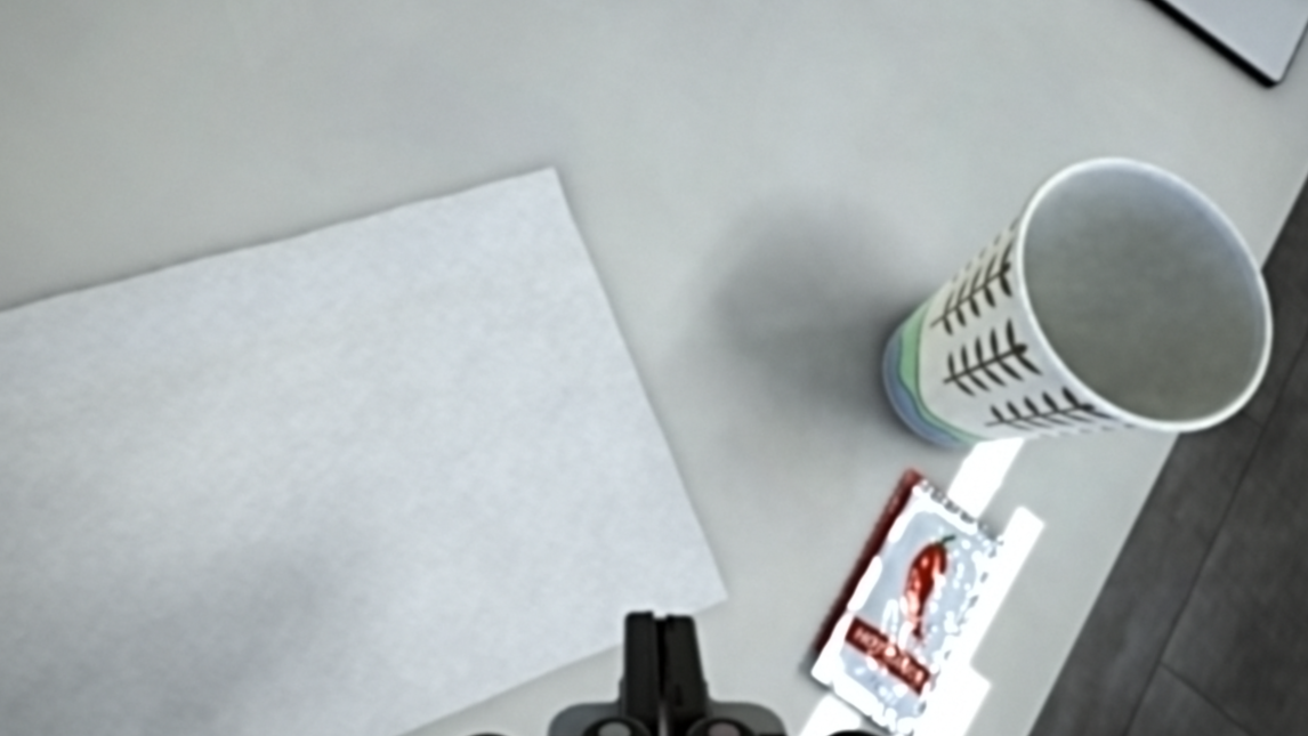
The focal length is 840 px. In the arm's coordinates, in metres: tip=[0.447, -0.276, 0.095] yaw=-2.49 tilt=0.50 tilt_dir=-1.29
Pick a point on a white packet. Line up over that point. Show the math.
White packet: pixel (891, 622)
Spot straight below the gripper: (575, 636)
Gap right in the picture ~ 0.121 m
Gap up in the picture ~ 0.005 m
Picture right, in the arm's axes = (cos(yaw), sin(yaw)) = (cos(-2.49), sin(-2.49)) = (-0.795, -0.606)
Picture up, in the arm's axes = (-sin(yaw), cos(yaw)) = (0.606, -0.795)
Move = gap right * picture right + gap up * picture up = 0.121 * (-0.795, -0.606) + 0.005 * (0.606, -0.795) = (-0.093, -0.077) m
Goal = tip + move = (0.447, -0.276) + (-0.093, -0.077) = (0.354, -0.353) m
Length of the move = sqrt((-0.093)**2 + (-0.077)**2) = 0.121 m
Lined up to begin with (within 0.02 m)? 0.121 >= 0.02, so no
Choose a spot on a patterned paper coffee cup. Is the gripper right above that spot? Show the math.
Patterned paper coffee cup: pixel (1149, 307)
Spot straight below the gripper: (575, 636)
Gap right in the picture ~ 0.197 m
Gap up in the picture ~ 0.115 m
Picture right, in the arm's axes = (cos(yaw), sin(yaw)) = (cos(-2.49), sin(-2.49)) = (-0.795, -0.606)
Picture up, in the arm's axes = (-sin(yaw), cos(yaw)) = (0.606, -0.795)
Move = gap right * picture right + gap up * picture up = 0.197 * (-0.795, -0.606) + 0.115 * (0.606, -0.795) = (-0.087, -0.211) m
Goal = tip + move = (0.447, -0.276) + (-0.087, -0.211) = (0.360, -0.487) m
Length of the move = sqrt((-0.087)**2 + (-0.211)**2) = 0.228 m
Lined up (within 0.02 m)? 0.228 >= 0.02, so no
